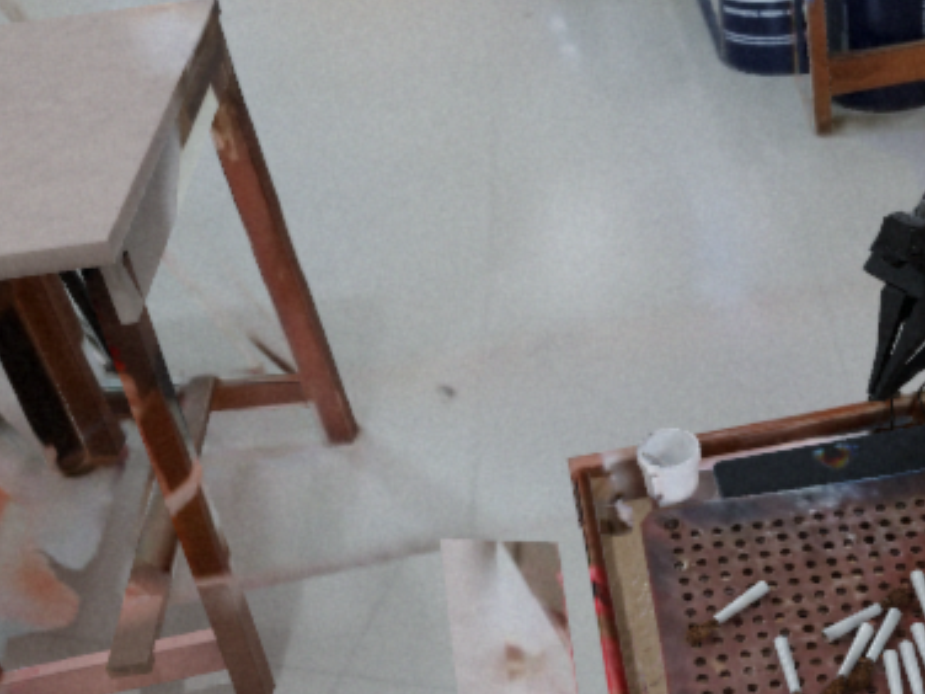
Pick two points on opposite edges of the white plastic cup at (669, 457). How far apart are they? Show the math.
True span ≈ 5.7 cm
Opposite edges: (669, 428), (669, 502)
Span in the image = 502 - 428 = 74 px
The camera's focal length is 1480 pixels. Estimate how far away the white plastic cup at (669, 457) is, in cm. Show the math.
Distance from the camera = focal length · true span / span in the image = 1480 · 5.7 / 74 = 114.0 cm
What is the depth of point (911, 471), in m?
1.07
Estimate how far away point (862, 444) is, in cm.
109.7
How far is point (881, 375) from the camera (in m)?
1.04
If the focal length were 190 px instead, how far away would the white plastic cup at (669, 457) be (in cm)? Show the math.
Distance from the camera = focal length · true span / span in the image = 190 · 5.7 / 74 = 14.6 cm
